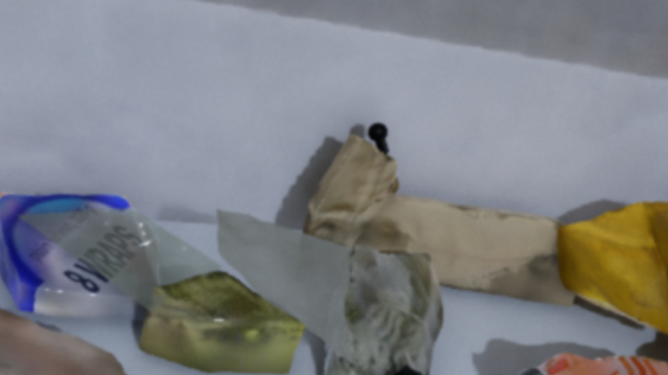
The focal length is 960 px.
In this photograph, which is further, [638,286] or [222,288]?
[638,286]

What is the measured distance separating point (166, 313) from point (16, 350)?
0.083 meters

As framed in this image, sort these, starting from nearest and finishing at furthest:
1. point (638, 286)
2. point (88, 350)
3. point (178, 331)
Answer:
point (88, 350), point (178, 331), point (638, 286)

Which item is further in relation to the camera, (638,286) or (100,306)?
(638,286)

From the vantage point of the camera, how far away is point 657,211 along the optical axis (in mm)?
693

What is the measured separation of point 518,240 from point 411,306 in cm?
14.1

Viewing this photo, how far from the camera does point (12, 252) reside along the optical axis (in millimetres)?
553

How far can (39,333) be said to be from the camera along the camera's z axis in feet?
1.629

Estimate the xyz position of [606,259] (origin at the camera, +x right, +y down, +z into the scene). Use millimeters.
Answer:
(198, 52, 692)

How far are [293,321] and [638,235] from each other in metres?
0.287

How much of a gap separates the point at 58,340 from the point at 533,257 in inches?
14.33

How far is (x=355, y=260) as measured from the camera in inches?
23.58

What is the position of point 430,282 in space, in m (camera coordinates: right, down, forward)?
(0.064, 0.063, 0.633)

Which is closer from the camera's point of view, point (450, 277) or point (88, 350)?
point (88, 350)

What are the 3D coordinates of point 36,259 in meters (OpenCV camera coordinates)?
(-0.170, 0.041, 0.556)

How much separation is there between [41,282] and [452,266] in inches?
11.45

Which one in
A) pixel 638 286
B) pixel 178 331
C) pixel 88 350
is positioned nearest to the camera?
pixel 88 350

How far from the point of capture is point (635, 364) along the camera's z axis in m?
0.585

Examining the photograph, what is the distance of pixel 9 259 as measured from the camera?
554mm

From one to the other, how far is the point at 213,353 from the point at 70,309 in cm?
8.7

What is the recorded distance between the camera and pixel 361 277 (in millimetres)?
592

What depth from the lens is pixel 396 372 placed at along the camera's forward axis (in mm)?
557

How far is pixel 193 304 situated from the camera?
533 millimetres
